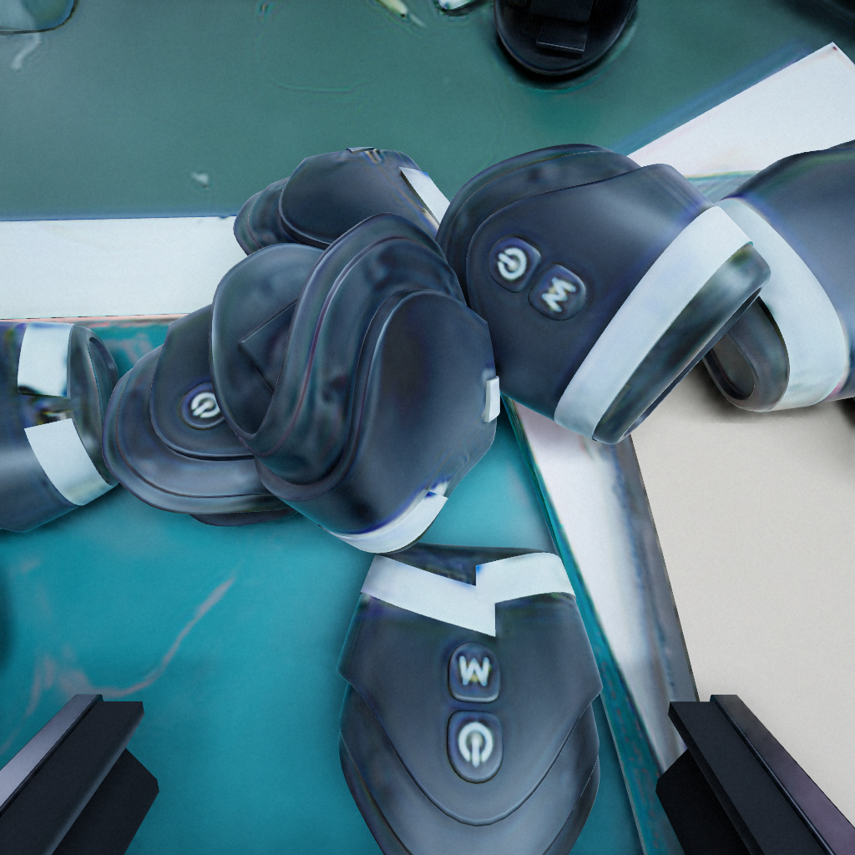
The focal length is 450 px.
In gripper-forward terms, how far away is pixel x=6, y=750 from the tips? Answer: 6 mm
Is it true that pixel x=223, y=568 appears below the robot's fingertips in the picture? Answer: no
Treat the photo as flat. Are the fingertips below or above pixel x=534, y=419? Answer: below
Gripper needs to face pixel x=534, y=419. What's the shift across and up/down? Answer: right by 33 mm and up by 46 mm
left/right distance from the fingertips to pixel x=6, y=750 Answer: left by 98 mm
